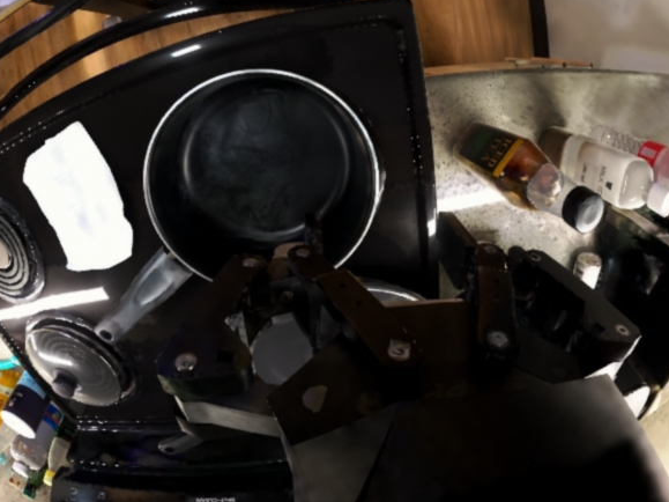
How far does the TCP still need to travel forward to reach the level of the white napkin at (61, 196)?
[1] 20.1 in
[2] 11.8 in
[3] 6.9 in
3
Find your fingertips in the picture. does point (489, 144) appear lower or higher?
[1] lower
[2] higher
2
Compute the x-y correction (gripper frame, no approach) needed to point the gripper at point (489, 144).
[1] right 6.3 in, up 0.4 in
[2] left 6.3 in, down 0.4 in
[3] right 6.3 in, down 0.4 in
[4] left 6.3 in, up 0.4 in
1
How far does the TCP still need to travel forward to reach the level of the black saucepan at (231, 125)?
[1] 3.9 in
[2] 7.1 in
2
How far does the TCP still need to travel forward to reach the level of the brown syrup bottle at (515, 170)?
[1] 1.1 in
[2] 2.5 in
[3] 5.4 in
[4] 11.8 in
3
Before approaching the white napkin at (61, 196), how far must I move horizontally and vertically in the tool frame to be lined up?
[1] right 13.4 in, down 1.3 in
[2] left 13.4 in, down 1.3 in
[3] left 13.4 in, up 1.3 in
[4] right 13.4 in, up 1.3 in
2
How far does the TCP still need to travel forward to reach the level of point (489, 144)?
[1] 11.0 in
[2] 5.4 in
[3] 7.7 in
3
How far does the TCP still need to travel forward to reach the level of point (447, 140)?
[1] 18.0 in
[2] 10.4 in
2
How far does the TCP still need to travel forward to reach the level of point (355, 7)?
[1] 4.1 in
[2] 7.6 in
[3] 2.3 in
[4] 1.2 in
2
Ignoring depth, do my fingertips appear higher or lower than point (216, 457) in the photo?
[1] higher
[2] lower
1
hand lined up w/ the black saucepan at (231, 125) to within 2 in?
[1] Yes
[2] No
2
